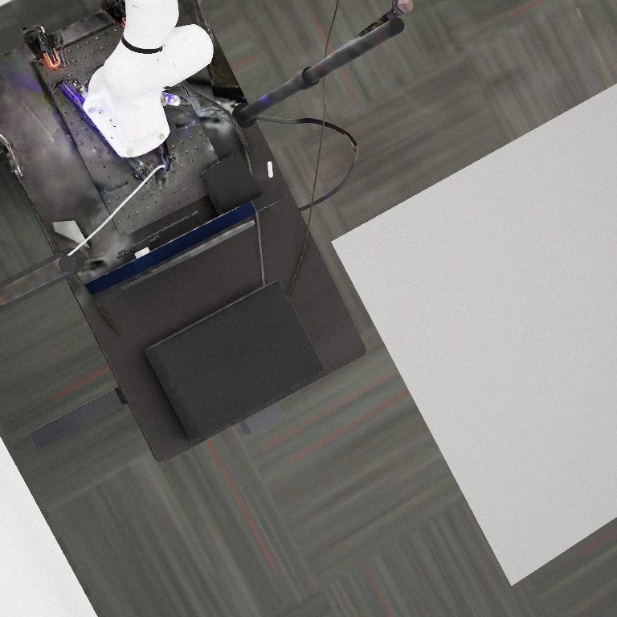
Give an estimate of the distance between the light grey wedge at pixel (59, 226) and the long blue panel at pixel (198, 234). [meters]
about 0.33 m

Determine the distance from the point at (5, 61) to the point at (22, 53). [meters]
about 0.05 m

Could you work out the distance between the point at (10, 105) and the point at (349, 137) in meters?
about 0.90 m

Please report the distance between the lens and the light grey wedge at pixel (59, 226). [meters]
about 4.50 m

